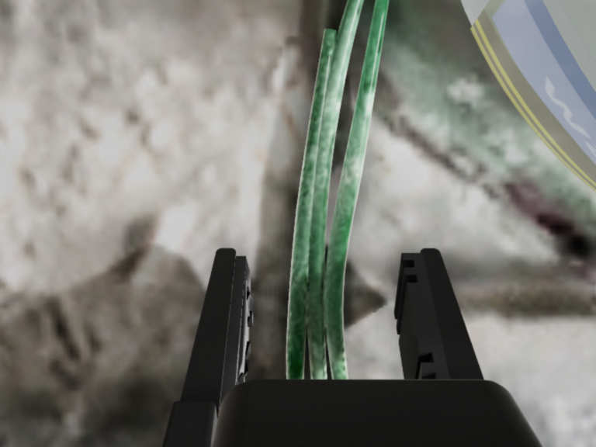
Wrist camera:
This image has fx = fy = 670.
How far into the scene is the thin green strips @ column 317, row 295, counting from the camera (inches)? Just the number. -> 5.4
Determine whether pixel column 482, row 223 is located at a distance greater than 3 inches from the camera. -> Yep
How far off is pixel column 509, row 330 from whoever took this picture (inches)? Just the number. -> 5.6
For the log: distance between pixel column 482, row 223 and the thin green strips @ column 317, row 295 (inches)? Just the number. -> 1.5
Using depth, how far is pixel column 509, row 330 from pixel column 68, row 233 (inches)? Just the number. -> 3.7
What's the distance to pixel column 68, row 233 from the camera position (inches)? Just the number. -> 5.6
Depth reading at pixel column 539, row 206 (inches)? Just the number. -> 5.5
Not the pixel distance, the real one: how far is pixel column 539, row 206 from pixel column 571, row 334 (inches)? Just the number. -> 1.1
